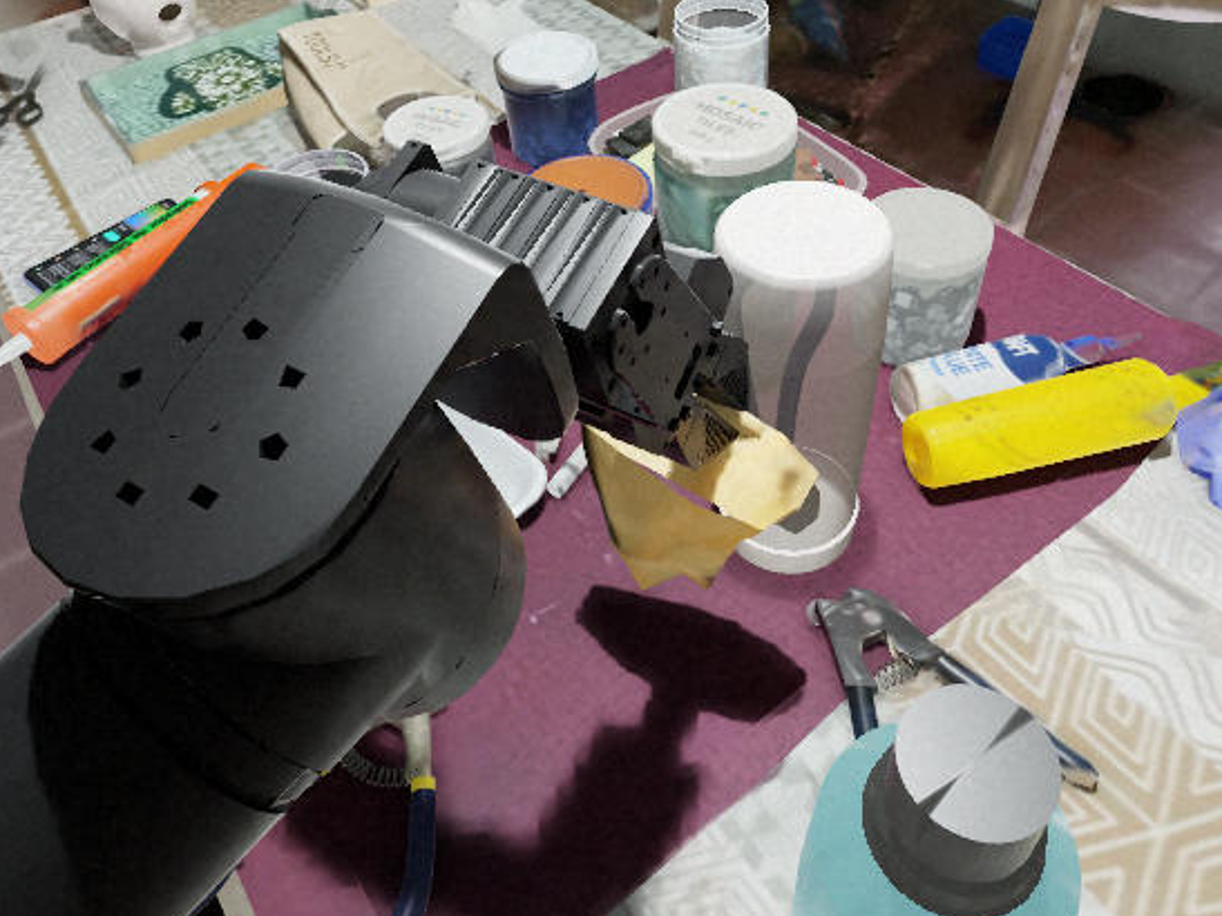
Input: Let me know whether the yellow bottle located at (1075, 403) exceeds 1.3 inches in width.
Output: yes
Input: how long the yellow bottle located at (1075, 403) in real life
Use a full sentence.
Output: A ruler laid along the yellow bottle located at (1075, 403) would read about 9.0 inches.
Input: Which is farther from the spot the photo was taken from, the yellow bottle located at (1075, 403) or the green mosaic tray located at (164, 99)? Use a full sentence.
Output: Comparing the green mosaic tray located at (164, 99) and the yellow bottle located at (1075, 403), the more distant object is the green mosaic tray.
